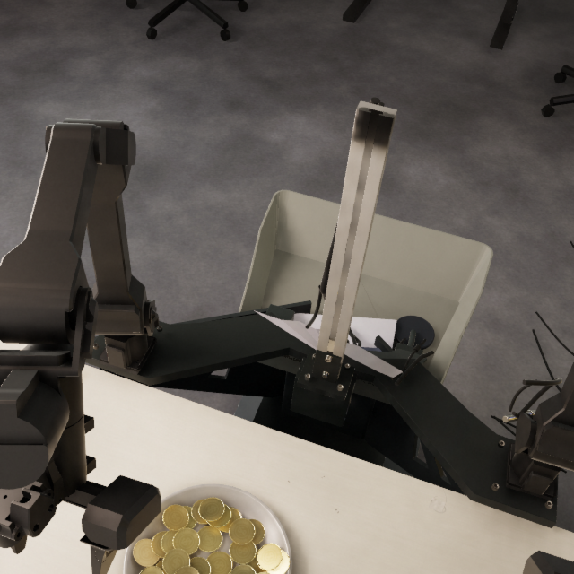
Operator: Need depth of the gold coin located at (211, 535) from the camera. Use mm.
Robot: 829
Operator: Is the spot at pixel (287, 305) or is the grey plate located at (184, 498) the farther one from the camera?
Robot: spot at pixel (287, 305)
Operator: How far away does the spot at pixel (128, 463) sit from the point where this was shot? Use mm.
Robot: 893
